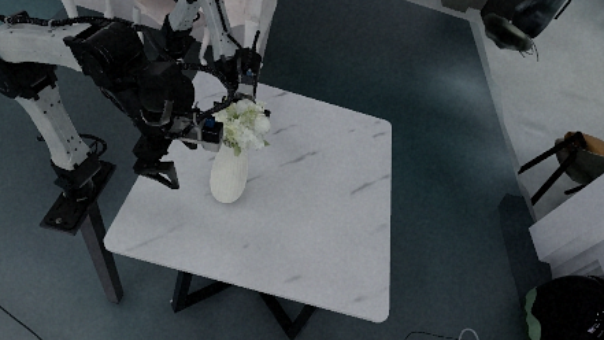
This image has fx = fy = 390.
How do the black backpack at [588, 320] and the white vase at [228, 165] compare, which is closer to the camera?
the white vase
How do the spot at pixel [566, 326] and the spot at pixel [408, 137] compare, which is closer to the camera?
the spot at pixel [566, 326]
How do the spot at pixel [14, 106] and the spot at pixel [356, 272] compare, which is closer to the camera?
the spot at pixel [356, 272]
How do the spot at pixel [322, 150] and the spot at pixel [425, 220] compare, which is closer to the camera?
the spot at pixel [322, 150]
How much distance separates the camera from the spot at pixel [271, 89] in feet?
about 4.5 ft
